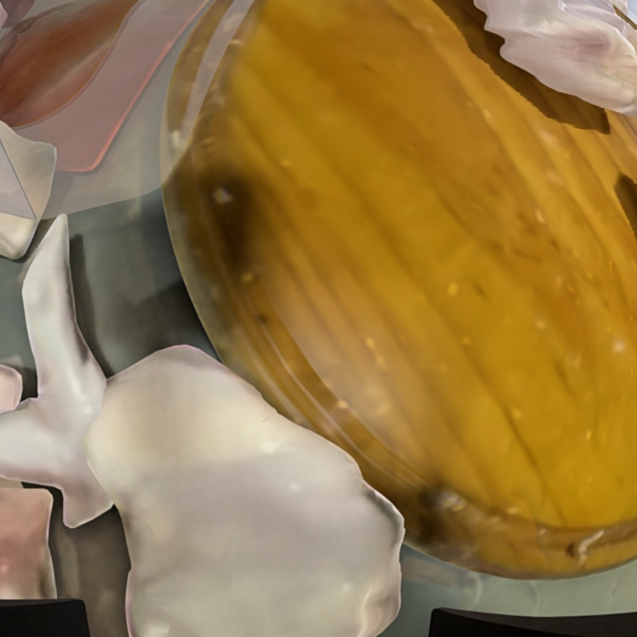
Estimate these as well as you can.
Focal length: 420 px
**what depth is point (253, 385) at
Report lengths in centimetres.**
10

**Are the camera and point (263, 494) separated by more than 5 cm? Reply YES or NO.**
YES

**At what distance from the camera does point (394, 213) appear (centimetres)?**
11

**Which would the camera see as farther away: the raw chicken @ (186, 483) or point (21, 347)?**
point (21, 347)

**Need depth of point (190, 237) from the camera. Report lengths in centimetres.**
10

